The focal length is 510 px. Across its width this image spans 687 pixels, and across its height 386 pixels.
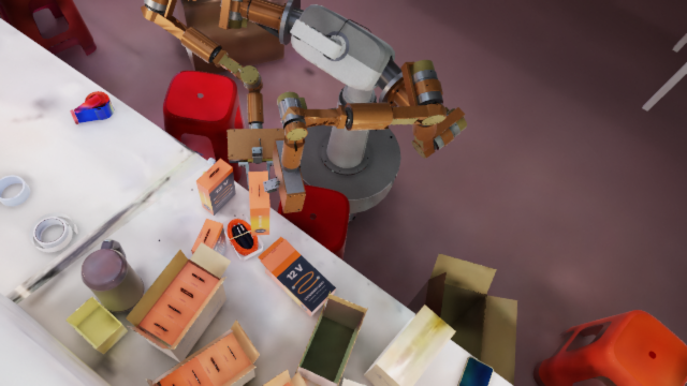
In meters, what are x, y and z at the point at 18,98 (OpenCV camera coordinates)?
(-1.184, -0.346, 1.870)

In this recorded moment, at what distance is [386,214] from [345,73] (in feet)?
4.212

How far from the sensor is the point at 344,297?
1.661 meters

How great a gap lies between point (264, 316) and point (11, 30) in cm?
153.0

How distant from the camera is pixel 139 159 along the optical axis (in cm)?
181.0

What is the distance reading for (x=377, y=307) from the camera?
1.659 m

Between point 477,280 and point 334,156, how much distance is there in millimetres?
858

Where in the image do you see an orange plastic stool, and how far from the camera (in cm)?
(624, 331), 202.5 cm

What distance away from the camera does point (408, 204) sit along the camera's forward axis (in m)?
2.817

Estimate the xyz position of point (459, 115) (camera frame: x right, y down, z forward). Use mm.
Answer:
(350, -234, 1543)

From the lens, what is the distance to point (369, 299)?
166.8cm

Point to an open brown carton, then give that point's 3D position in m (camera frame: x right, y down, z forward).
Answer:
[341, 316], at (-0.005, 0.375, 1.549)

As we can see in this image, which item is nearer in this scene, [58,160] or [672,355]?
[58,160]

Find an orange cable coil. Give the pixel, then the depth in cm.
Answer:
(244, 248), 166.7 cm

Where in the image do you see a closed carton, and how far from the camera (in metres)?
(404,350), 1.405 metres

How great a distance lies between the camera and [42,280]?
156.9 centimetres

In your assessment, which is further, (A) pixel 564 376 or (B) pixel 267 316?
(A) pixel 564 376

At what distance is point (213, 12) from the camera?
2.686 meters

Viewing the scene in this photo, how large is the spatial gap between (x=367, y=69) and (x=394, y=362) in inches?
34.07

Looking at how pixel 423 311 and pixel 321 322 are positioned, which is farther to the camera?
pixel 321 322

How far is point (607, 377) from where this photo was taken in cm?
203.7
